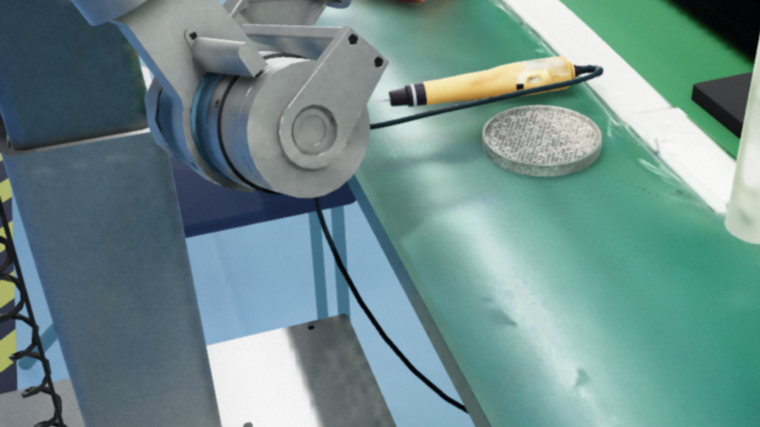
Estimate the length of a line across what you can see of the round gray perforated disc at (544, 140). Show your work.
True size ≈ 12.3 cm
Endpoints: (482, 140), (601, 140)
Size in the image = 601 - 482 = 119 px
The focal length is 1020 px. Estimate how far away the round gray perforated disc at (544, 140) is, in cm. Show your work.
Depth = focal length × true size / size in the image = 1020 × 12.3 / 119 = 105.4 cm
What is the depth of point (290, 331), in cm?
153.8
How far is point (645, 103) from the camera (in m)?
1.119
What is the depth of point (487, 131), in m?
1.069
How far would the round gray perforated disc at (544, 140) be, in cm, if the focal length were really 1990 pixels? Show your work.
Depth = focal length × true size / size in the image = 1990 × 12.3 / 119 = 205.7 cm
